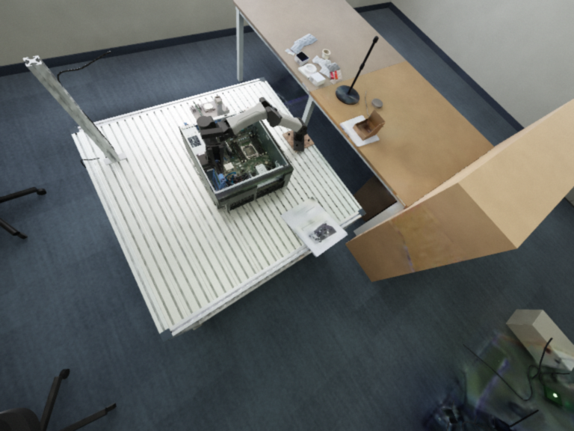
- the depth at the small open carton at <374, 123>?
- 166 cm
- Estimate how far from the lens the stand at <345, 91> is.
- 180 cm
- At what distance from the camera does the white rectangular slab at <357, 141> appear?
- 164 cm
- Tell me how far into the scene the spot at <78, 206> sits, measured from the camera.
- 183 cm
- Of the two, the spot at <281, 290> and the spot at <134, 156>, which one is farther back?
- The spot at <281, 290>
- camera to the spot at <288, 286> distance pls
- 191 cm
